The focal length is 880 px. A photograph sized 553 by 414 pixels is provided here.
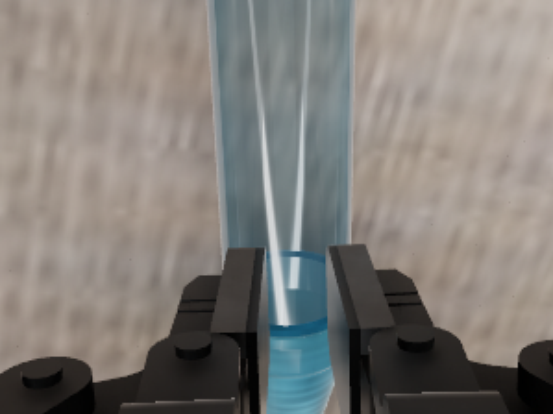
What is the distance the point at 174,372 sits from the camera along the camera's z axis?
4.36 inches

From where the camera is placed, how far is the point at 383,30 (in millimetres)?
190

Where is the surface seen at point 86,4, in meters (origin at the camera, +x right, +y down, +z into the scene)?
(-0.039, -0.041, 0.177)

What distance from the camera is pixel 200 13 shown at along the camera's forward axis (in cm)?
18.2

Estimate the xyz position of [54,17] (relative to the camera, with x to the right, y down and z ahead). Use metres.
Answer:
(-0.045, -0.039, 0.177)

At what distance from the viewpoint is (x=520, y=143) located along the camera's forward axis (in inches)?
8.18

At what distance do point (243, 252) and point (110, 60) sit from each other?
0.057 metres

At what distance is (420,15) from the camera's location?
0.189 metres

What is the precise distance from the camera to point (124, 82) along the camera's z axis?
0.186 meters

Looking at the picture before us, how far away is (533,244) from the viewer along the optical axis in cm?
22.2

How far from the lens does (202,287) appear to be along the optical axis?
14.9 cm

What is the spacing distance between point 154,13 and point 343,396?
8.9 centimetres

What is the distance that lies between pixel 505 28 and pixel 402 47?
0.024 m

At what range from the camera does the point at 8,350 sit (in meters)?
0.211

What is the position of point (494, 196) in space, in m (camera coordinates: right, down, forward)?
(0.053, -0.003, 0.213)
